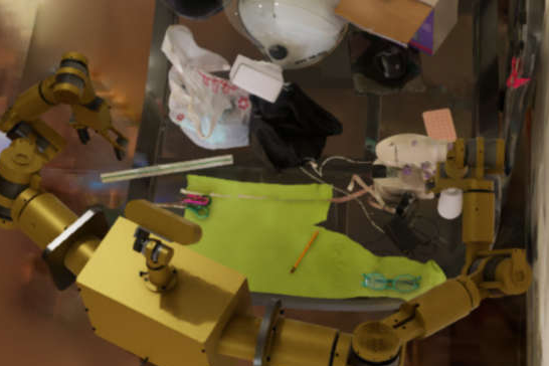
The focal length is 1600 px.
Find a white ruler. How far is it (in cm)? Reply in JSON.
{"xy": [146, 170], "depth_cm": 401.7}
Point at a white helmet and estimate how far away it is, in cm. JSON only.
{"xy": [264, 4], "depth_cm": 397.6}
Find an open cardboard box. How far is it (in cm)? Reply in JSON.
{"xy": [416, 7], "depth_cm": 394.2}
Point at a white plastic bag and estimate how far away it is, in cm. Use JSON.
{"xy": [227, 118], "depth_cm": 398.2}
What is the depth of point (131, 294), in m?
3.218
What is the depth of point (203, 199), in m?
3.971
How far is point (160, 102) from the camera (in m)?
4.135
